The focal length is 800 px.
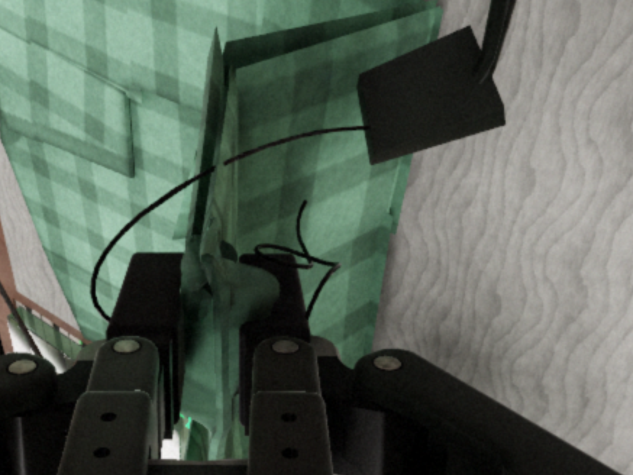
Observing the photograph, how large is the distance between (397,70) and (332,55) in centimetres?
2.1

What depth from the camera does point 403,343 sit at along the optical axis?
38.0cm

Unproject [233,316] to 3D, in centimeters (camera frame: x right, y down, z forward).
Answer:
(-1.7, 1.6, 16.5)

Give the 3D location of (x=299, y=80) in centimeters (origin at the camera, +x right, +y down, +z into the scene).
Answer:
(-0.5, -4.4, 22.2)

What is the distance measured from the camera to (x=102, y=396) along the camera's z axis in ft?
0.415

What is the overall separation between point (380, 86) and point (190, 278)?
0.081 metres

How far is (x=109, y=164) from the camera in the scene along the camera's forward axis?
1.347ft

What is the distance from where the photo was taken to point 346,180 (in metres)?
0.268

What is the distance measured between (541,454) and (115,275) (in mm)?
388

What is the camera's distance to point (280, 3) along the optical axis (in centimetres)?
29.2

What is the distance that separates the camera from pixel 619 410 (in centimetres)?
33.3

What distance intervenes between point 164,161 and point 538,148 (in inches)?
7.33

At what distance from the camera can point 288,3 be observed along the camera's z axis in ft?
0.947

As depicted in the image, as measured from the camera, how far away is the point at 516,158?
0.290m

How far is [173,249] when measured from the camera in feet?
1.413

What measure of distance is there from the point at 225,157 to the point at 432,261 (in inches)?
6.87

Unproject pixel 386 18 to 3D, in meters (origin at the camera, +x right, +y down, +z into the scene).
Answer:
(0.020, -0.066, 0.238)

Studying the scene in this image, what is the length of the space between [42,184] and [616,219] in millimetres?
325
